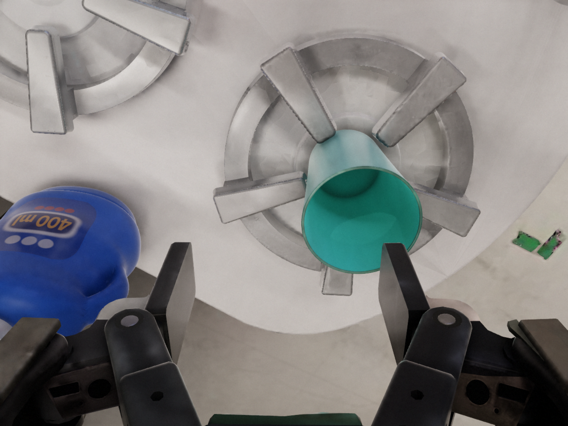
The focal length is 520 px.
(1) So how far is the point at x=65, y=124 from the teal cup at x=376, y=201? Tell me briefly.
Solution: The estimated distance from the teal cup at x=376, y=201 to the point at x=65, y=124 is 16 centimetres.
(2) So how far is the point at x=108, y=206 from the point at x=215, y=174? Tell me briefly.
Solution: The estimated distance from the point at x=215, y=174 to the point at x=108, y=206 is 6 centimetres.
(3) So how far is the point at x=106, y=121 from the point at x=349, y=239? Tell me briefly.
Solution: The estimated distance from the point at x=349, y=239 to the point at x=106, y=121 is 14 centimetres.
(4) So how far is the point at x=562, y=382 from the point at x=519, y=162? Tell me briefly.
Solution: The estimated distance from the point at x=519, y=162 to the point at x=562, y=382 is 20 centimetres.
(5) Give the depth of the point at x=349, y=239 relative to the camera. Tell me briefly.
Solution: The point at x=349, y=239 has a depth from the camera of 24 centimetres.
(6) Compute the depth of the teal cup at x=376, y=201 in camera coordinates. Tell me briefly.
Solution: The range from the camera to the teal cup at x=376, y=201 is 26 centimetres.
